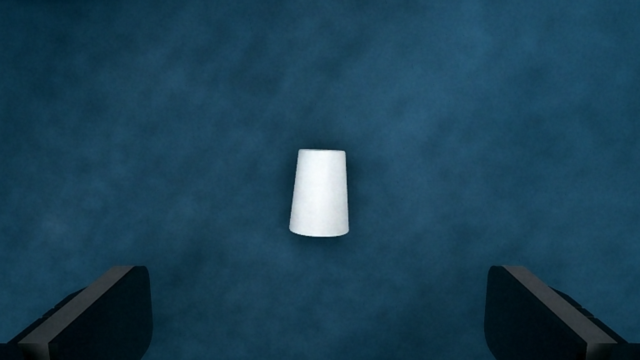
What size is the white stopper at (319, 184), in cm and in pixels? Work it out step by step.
Physical span ≈ 2.7 cm
Opposite edges: (319, 149), (319, 236)
Span in pixels = 236 − 149 = 87 px
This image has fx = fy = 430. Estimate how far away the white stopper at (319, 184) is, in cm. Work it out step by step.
Distance = focal length × physical span / span in pixels = 430 × 2.7 / 87 = 13.3 cm
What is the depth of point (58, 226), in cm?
15.2
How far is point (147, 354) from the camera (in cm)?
16.2
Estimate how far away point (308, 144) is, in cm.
14.9
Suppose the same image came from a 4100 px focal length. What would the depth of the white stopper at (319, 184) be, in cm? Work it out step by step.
Distance = focal length × physical span / span in pixels = 4100 × 2.7 / 87 = 127.2 cm
